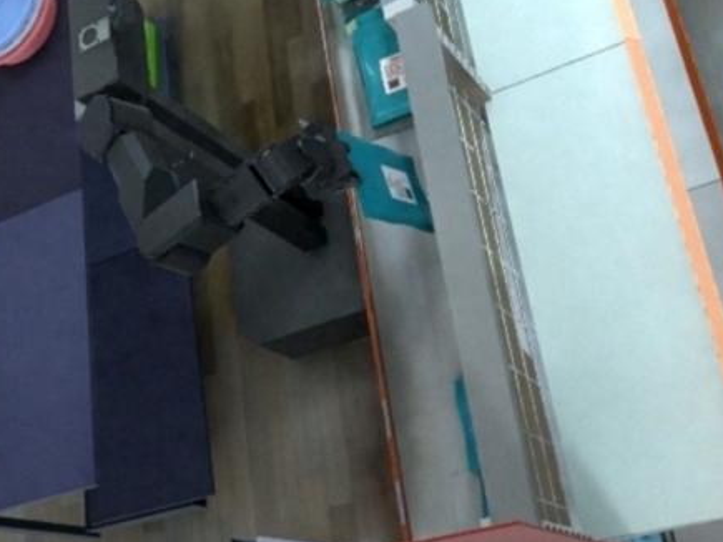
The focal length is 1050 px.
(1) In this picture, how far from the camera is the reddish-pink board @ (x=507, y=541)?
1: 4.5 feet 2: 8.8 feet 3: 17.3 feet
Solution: 1
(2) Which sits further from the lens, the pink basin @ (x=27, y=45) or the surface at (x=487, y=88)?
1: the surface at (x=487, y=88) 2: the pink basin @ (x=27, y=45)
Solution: 2
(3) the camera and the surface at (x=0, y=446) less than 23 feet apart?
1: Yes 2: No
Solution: 1
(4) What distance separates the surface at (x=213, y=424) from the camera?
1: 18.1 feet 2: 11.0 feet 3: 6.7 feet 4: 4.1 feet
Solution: 2
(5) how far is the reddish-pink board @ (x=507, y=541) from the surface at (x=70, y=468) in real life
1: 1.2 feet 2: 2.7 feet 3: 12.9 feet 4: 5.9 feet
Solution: 4
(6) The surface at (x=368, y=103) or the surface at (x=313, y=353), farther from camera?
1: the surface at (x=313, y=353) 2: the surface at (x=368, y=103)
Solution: 1
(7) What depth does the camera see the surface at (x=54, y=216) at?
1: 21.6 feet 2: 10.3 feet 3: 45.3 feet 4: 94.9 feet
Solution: 2
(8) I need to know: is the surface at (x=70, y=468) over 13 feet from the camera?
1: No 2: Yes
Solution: 1
